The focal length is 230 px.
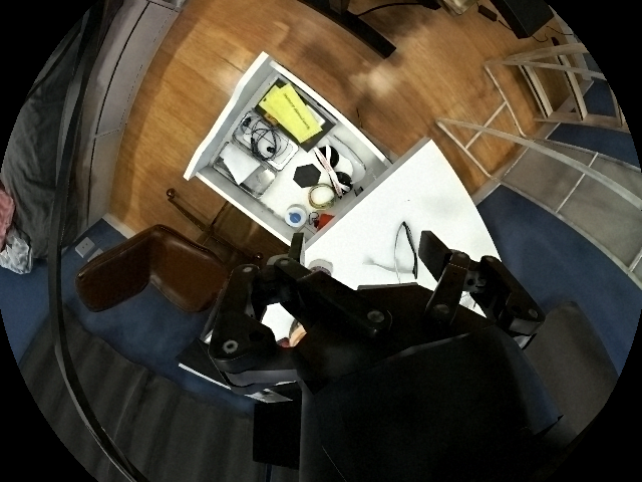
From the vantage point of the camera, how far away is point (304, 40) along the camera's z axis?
0.747m

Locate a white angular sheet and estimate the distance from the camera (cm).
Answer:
(241, 171), 50.9 cm

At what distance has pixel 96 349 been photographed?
68.0 centimetres

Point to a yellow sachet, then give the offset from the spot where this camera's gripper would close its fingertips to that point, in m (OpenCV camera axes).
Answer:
[303,122], offset (-0.069, -0.251, 0.269)

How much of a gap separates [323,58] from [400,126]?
0.493 metres

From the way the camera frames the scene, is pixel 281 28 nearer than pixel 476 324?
No

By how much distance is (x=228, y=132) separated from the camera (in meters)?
0.469

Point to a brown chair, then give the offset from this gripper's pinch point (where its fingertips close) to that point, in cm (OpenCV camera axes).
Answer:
(195, 284), offset (-64.3, 21.7, 79.9)

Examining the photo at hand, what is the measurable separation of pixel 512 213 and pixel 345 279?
0.968 metres

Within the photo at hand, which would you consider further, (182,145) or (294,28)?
(182,145)

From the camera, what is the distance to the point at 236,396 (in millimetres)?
1162

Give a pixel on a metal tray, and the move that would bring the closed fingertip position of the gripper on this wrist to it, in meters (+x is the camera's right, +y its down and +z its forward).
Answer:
(286, 156), offset (-0.112, -0.194, 0.330)

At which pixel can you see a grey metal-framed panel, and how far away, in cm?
(559, 167), 55.2 cm

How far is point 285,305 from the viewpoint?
11.6 cm

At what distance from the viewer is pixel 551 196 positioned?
0.563 meters

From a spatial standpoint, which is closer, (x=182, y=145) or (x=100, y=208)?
(x=182, y=145)

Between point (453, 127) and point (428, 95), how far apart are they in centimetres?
21.3

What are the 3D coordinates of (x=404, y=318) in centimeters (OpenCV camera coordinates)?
(3.1, 2.9, 7.7)

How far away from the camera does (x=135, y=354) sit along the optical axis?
35.39 inches

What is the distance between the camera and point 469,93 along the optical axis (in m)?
0.812

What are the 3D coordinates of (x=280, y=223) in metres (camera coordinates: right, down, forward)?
(-0.107, -0.046, 0.588)

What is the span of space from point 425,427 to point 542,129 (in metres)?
1.724
